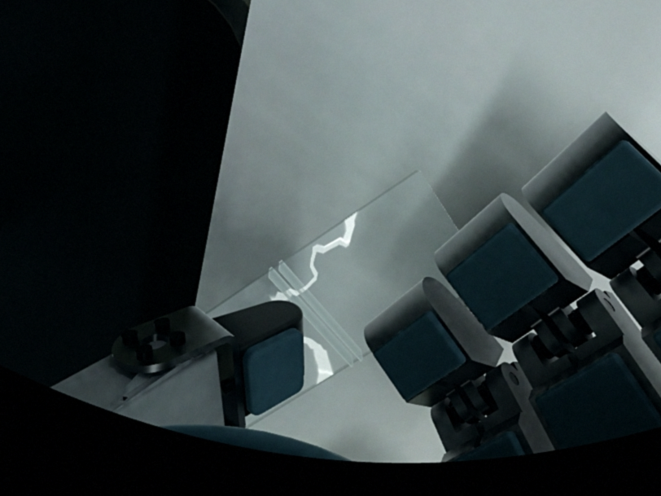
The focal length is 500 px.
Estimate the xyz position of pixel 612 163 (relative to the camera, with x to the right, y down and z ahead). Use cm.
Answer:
(5.8, -1.7, 10.0)

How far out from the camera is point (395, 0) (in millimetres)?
127

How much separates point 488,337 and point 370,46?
8.6 centimetres

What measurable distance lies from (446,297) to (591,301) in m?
0.04

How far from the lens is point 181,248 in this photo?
0.54 metres

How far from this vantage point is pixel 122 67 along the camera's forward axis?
1.487 ft

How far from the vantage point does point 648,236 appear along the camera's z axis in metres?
0.11

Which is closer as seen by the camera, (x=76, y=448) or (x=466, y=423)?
(x=76, y=448)

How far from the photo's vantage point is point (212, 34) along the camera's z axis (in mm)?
442

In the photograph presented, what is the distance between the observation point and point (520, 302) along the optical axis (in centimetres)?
11.8

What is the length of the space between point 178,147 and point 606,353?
449mm

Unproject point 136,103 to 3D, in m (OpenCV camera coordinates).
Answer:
(-0.178, -0.132, 0.468)

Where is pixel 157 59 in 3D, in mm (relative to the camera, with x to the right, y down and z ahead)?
(-152, -167, 450)

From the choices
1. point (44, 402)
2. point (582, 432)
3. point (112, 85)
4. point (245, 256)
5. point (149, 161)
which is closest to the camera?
point (44, 402)

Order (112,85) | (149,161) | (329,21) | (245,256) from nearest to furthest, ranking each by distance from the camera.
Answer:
(329,21), (245,256), (112,85), (149,161)

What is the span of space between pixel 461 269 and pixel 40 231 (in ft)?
1.71

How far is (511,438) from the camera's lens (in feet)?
0.38

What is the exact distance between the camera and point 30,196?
1.670 ft

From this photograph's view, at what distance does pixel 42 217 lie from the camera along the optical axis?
52.0 cm

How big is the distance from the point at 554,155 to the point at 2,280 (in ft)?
1.93

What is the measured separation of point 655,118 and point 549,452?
16.2 cm
